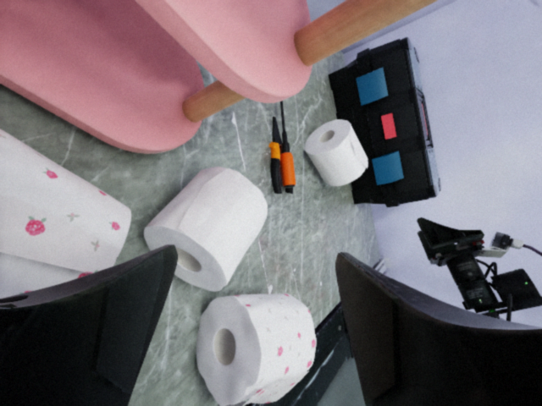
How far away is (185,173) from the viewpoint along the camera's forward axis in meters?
0.356

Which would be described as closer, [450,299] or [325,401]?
[325,401]

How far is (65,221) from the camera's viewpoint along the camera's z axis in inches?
6.41

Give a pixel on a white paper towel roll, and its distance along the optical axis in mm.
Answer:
(272, 356), 287 mm

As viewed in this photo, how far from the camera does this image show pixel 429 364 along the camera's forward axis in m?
0.067

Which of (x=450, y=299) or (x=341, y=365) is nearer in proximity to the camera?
(x=341, y=365)

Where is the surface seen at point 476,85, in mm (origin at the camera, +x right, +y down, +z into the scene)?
(579, -333, 767)

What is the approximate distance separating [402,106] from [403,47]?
138 millimetres

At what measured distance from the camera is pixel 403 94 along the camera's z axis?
2.215 ft

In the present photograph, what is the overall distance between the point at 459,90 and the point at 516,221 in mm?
410

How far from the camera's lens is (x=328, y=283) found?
2.027ft

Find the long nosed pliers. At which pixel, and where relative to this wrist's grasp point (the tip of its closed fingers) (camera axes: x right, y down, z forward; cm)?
(275, 159), offset (1.6, -10.0, 36.0)

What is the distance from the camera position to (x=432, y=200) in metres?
0.880

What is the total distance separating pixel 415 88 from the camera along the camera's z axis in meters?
0.664

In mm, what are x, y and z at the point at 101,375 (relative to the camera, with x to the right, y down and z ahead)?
(-53, 54, 85)

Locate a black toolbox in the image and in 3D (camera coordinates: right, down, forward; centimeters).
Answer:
(378, 109), at (27.6, -24.1, 70.1)

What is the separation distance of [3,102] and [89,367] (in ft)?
0.849

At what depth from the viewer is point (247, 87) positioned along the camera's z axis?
0.592ft

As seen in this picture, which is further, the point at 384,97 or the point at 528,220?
the point at 528,220

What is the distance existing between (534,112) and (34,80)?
102.8 centimetres
